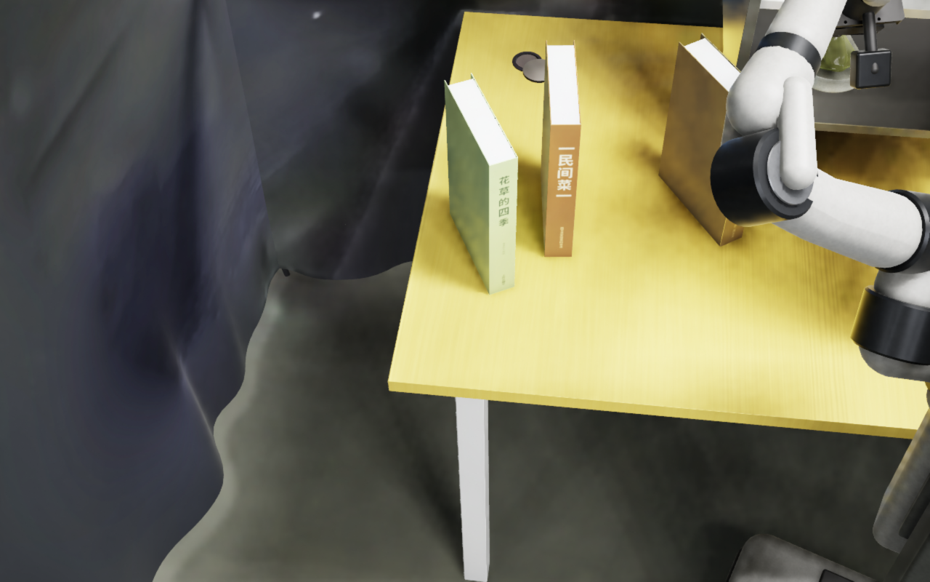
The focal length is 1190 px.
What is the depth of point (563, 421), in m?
2.480
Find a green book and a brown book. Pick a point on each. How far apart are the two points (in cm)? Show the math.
Green book: pixel (490, 206), depth ≈ 158.1 cm
Brown book: pixel (559, 177), depth ≈ 164.0 cm
Difference across the image ≈ 10.6 cm
Depth difference = 164.0 − 158.1 = 5.9 cm
Total distance = √(difference across the image² + depth difference²) = √(10.6² + 5.9²) = 12.1 cm
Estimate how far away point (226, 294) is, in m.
2.377
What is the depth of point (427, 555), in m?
2.299
